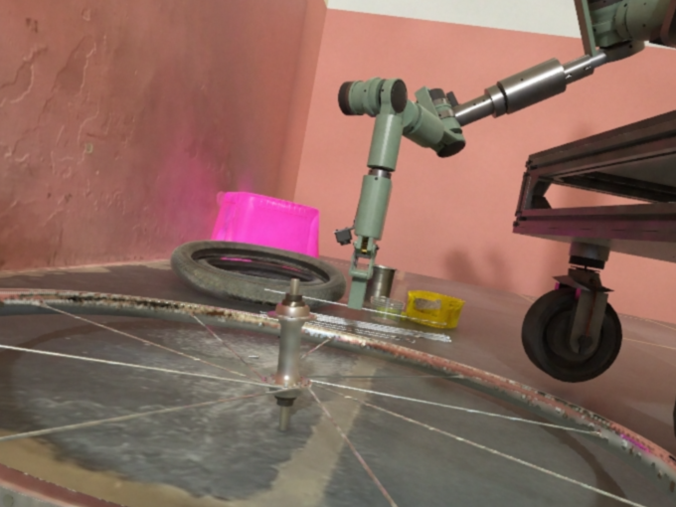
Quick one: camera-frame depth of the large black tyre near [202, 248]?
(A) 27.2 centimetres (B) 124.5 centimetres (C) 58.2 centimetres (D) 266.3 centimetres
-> B
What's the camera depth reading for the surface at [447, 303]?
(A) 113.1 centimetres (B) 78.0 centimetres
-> A
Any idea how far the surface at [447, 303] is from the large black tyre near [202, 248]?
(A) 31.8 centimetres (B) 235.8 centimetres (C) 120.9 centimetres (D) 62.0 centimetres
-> D
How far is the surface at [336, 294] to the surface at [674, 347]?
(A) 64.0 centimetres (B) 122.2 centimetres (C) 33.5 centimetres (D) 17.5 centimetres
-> B
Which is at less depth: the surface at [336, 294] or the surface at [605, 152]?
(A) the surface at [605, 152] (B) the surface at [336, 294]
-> A
